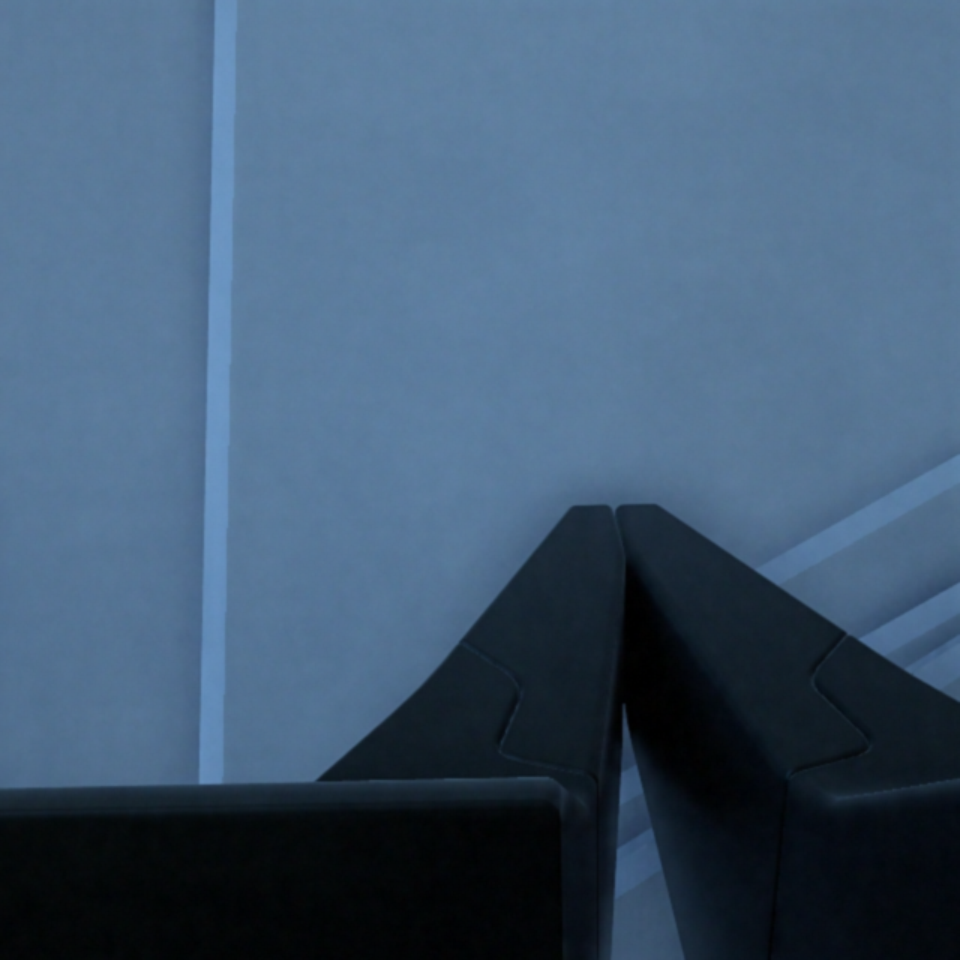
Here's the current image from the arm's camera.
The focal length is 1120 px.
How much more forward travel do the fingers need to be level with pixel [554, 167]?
Looks like 4.3cm.
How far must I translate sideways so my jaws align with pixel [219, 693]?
Approximately 4.3cm to the left.
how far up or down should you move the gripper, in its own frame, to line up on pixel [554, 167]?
The up/down move of the end effector in its own frame that lines it up with pixel [554, 167] is 3.0cm up.
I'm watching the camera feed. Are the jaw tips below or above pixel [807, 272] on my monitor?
In the picture, the jaw tips are below pixel [807, 272].
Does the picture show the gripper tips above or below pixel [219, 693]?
In the picture, the gripper tips are above pixel [219, 693].
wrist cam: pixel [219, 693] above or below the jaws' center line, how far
Jog 2.2cm down.
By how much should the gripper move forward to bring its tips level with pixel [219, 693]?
It's 0.6cm.
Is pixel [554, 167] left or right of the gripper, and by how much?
Close to 0.5cm to the left.
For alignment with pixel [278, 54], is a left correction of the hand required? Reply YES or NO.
YES
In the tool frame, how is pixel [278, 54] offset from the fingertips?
Go 3.9cm to the left, 4.2cm up and 4.8cm forward.
